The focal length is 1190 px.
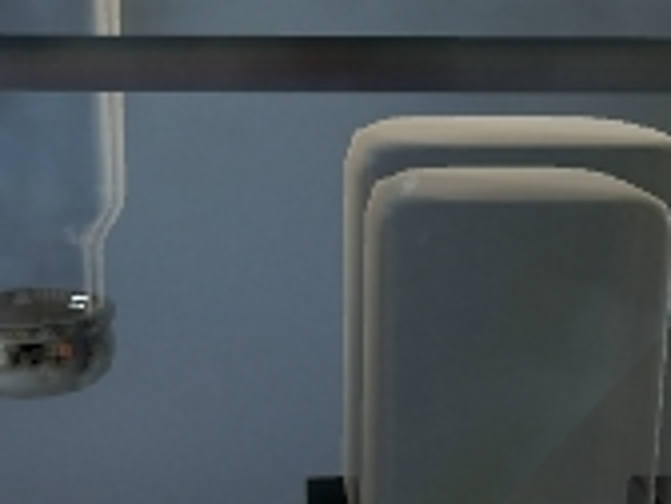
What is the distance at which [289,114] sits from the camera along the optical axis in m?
0.308

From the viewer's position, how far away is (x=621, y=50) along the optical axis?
21.3 cm

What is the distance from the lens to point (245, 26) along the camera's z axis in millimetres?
292

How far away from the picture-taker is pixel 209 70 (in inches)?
8.26

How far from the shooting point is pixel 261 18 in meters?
0.290

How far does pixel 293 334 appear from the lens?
35.6 cm

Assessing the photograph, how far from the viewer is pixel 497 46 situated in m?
0.212

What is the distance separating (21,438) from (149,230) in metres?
0.098

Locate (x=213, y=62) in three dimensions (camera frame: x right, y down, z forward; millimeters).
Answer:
(-21, -33, 210)

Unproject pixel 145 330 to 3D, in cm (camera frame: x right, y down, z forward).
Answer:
(-5.7, 2.3, 35.4)

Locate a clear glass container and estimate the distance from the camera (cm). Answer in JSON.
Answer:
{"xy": [513, 406], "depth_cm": 13.2}

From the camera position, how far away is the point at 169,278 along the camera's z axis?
13.43 inches
